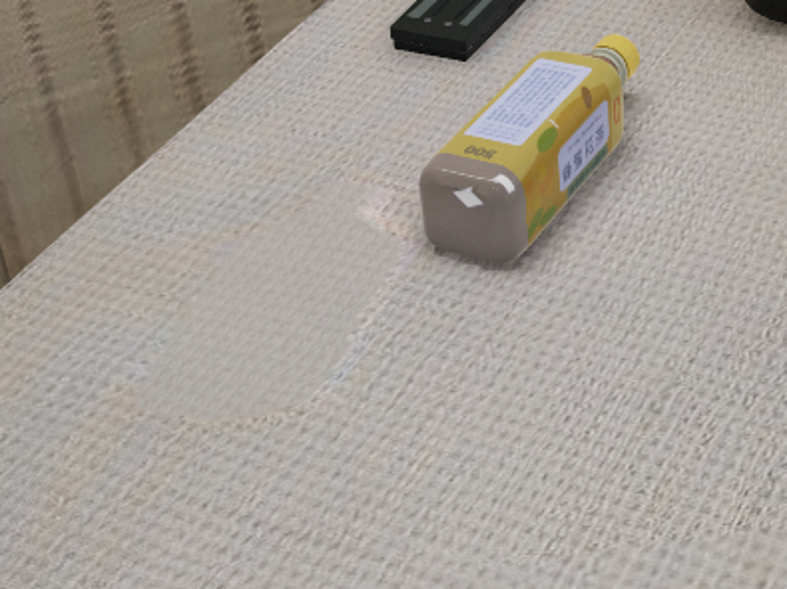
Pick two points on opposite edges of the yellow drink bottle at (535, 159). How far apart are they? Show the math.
Real size ~ 7.5 cm
Opposite edges: (483, 107), (572, 196)
Apparent size = sqrt((572 - 483)**2 + (196 - 107)**2) = 126 px
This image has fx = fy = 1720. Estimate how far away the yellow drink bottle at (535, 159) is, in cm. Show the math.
Depth = focal length * real size / apparent size = 1720 * 7.5 / 126 = 102.4 cm
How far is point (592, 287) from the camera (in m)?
0.970
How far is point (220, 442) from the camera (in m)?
0.887
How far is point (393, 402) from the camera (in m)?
0.902
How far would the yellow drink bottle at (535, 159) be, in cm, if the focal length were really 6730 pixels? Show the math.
Depth = focal length * real size / apparent size = 6730 * 7.5 / 126 = 400.6 cm
